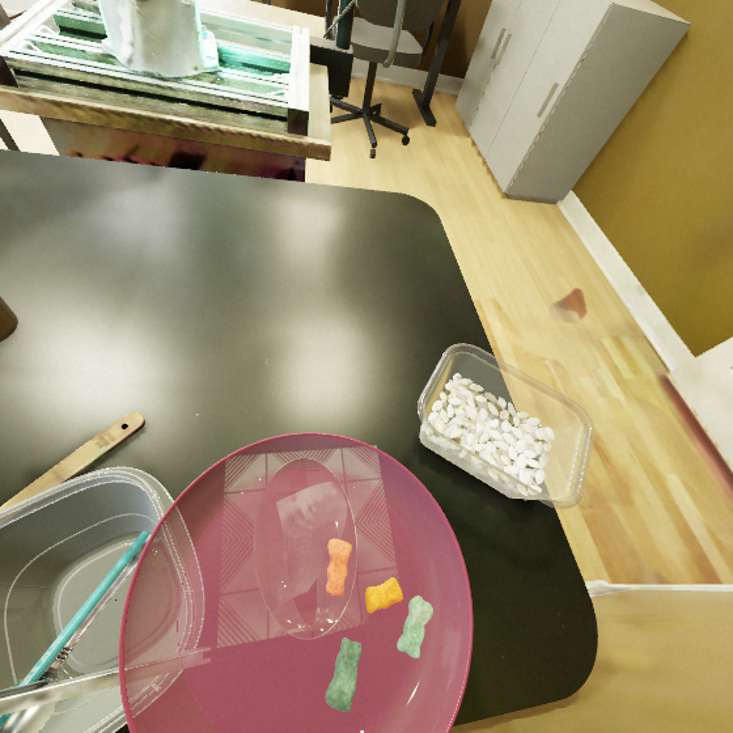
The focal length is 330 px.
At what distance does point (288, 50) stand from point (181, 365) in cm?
88.4

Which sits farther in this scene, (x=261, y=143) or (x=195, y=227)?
(x=261, y=143)

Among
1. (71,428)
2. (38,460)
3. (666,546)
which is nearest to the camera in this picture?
(38,460)

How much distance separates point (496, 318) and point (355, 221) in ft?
3.964

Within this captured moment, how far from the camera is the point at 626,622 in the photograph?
22.69 inches

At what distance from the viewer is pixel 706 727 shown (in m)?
0.238

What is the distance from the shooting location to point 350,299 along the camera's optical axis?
0.520 m

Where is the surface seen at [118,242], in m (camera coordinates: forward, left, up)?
(0.485, 0.366, 0.174)

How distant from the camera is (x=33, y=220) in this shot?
47.4 centimetres

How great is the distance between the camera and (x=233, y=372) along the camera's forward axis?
0.404m

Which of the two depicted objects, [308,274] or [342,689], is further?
[308,274]

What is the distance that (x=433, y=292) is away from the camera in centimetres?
57.1

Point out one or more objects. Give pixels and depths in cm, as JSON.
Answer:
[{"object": "pink plastic plate", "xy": [265, 731], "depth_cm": 14.7}, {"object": "pale green sweet", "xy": [416, 634], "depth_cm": 17.9}]

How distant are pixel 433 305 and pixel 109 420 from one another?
18.39 inches

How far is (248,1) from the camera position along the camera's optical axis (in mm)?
1026

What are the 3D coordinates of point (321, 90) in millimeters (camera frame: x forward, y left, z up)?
(791, 104, 592)

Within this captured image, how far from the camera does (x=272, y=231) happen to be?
57.3 cm

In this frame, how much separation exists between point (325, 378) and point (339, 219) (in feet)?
1.135
